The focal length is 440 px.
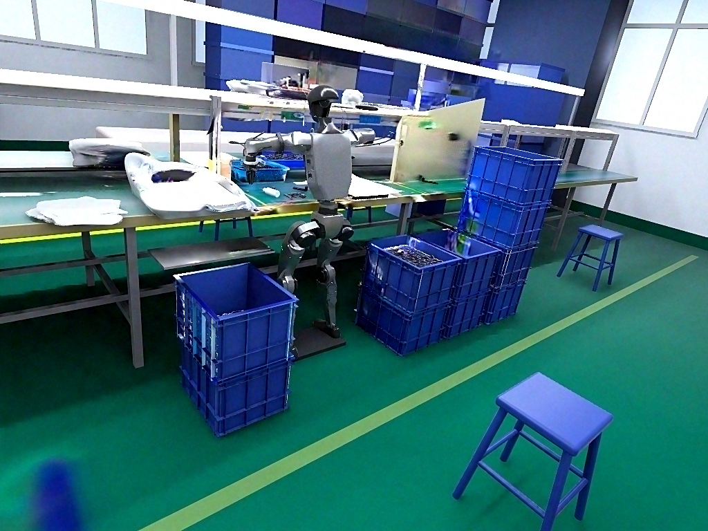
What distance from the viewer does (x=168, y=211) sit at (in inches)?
63.03

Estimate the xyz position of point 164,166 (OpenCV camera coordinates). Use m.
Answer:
(-0.812, -0.422, 1.901)

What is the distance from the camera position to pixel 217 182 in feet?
6.632

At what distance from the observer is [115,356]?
2068 mm

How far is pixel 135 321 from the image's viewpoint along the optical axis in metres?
1.926

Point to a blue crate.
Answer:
[428, 281]

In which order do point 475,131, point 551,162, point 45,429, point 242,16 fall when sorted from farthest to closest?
point 475,131 → point 551,162 → point 242,16 → point 45,429

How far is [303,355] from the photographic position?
2.234 m

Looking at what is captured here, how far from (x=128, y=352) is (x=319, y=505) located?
120.0 cm

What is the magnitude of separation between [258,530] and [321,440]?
1.428 ft

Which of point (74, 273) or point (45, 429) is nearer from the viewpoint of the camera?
point (45, 429)

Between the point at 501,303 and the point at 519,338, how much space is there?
0.819ft

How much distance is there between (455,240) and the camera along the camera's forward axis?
284.2cm

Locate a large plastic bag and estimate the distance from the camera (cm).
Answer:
[150, 170], 188.6 cm

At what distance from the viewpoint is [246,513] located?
1.428 metres

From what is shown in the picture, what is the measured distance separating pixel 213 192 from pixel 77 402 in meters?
1.002

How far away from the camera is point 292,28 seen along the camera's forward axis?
2614 millimetres

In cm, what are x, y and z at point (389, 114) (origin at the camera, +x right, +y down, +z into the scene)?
(21.3, -90.3, 265.5)

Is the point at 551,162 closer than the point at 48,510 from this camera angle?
No
